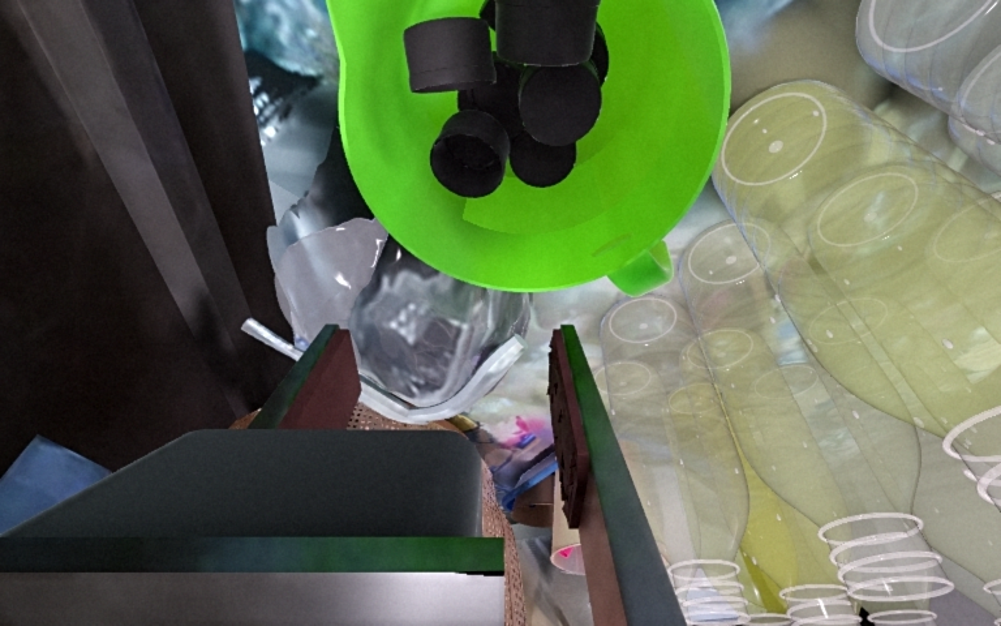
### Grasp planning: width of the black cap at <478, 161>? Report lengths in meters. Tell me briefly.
Close to 0.031 m.

